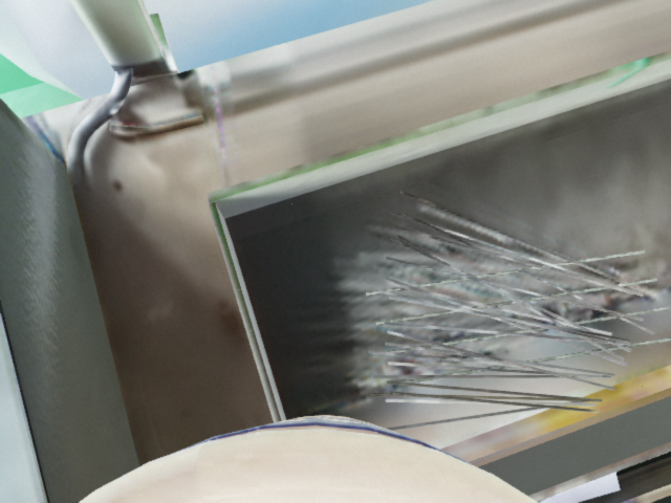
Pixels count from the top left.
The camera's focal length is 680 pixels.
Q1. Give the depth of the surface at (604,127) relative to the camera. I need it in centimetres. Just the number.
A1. 33.3

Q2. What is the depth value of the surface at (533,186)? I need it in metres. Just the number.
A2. 0.324

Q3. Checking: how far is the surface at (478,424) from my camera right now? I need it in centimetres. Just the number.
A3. 29.8

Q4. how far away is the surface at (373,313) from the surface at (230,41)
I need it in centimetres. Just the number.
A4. 43.1

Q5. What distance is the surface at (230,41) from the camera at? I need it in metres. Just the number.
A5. 0.652

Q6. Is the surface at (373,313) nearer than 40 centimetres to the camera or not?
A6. yes

